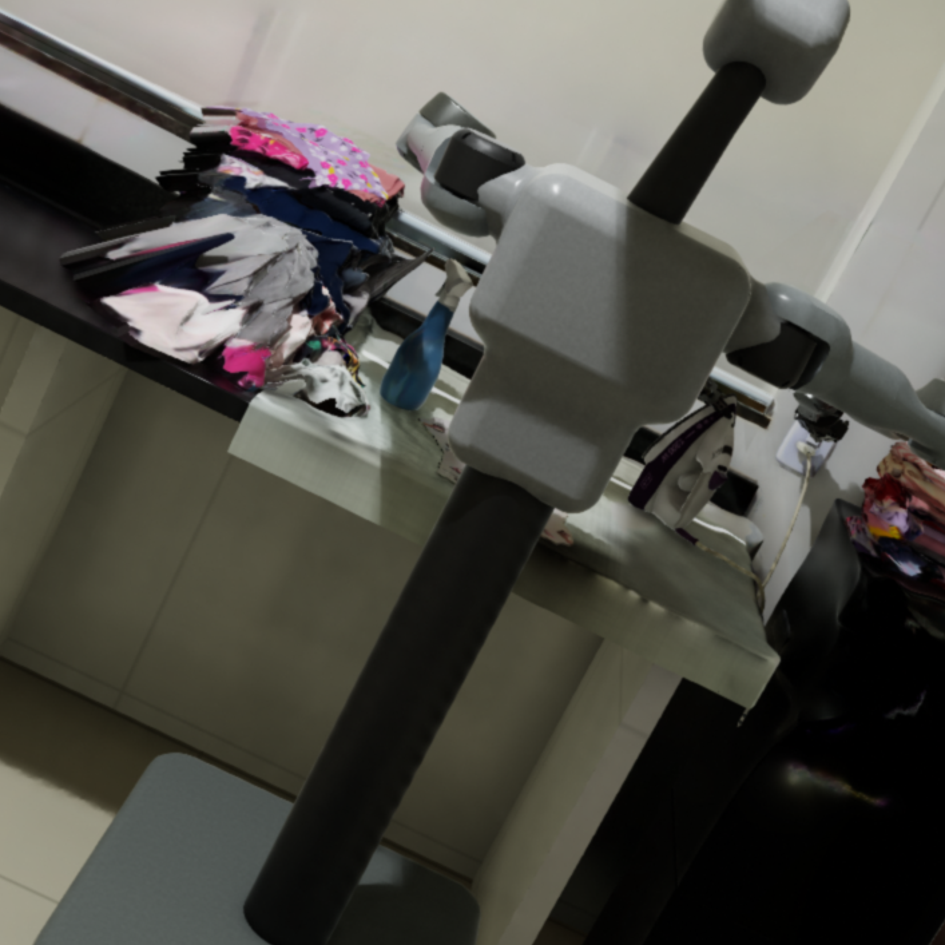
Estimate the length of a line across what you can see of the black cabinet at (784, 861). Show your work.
True size ~ 49.4 cm
Edge pixels: (667, 795), (929, 944)
Apparent size = sqrt((929 - 667)**2 + (944 - 795)**2) = 301 px
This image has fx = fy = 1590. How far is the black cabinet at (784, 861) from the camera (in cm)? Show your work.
Distance from the camera = focal length * true size / apparent size = 1590 * 49.4 / 301 = 261.0 cm
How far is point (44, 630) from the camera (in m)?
3.003
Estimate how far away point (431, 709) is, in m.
2.088
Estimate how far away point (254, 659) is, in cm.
299.8
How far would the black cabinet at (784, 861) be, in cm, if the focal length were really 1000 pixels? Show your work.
Distance from the camera = focal length * true size / apparent size = 1000 * 49.4 / 301 = 164.1 cm
